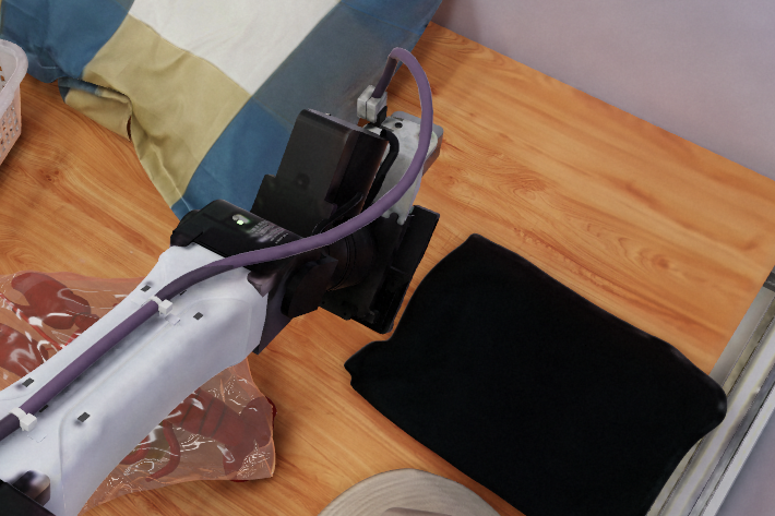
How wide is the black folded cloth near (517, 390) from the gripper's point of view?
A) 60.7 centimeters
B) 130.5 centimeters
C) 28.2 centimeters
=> C
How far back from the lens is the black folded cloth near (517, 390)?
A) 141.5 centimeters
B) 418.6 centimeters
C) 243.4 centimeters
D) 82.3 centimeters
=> D
